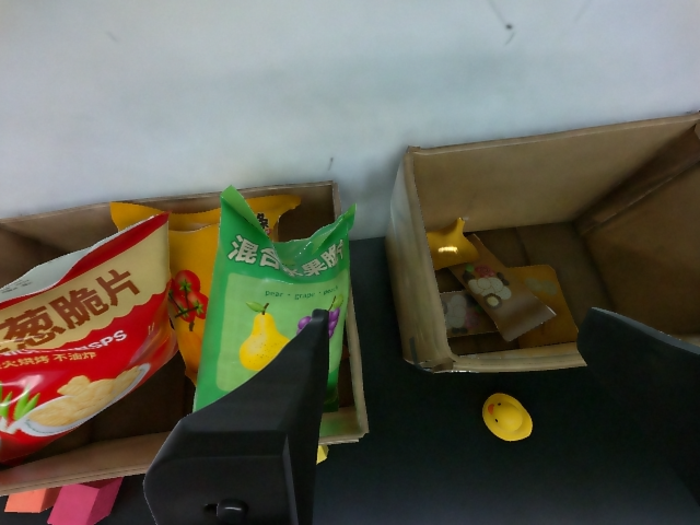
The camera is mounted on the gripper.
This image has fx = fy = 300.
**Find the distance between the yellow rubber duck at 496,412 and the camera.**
approx. 312 millimeters

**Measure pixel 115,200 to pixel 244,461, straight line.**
approx. 311 millimeters

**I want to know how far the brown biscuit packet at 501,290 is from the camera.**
approx. 343 millimeters

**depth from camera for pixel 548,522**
approx. 312 millimeters

